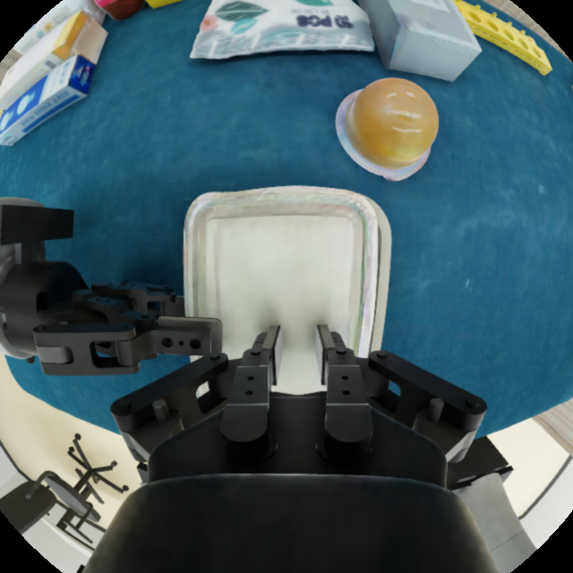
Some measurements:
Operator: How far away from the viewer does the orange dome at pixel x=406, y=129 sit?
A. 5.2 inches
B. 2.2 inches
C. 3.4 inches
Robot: A
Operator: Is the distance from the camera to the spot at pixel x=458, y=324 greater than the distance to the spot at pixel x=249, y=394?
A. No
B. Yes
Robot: B
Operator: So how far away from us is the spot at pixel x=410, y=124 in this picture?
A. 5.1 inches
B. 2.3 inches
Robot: A
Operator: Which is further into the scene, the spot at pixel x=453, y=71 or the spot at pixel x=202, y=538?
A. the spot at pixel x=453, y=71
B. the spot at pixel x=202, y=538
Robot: A
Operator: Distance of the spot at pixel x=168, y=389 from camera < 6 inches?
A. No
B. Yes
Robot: B
